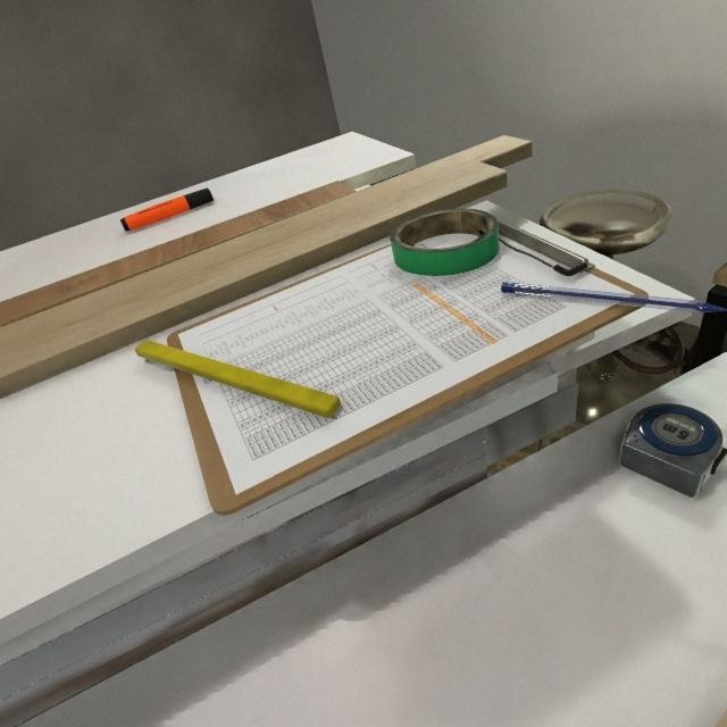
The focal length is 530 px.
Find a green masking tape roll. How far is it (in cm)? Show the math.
Pixel: (423, 261)
Endpoints: (392, 251), (498, 233)
Size in the image = √((498 - 392)² + (251 - 233)²) = 108 px
Physical size ≈ 9.2 cm
Depth = focal length × physical size / size in the image = 530 × 9.2 / 108 = 45.1 cm
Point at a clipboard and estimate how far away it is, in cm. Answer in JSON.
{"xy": [417, 360], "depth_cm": 36.9}
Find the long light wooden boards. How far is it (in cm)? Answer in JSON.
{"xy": [441, 187], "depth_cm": 57.1}
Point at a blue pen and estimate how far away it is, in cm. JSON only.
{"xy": [628, 299], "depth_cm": 36.5}
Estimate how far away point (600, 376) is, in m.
1.670
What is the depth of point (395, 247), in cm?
46.5
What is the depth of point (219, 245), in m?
0.570
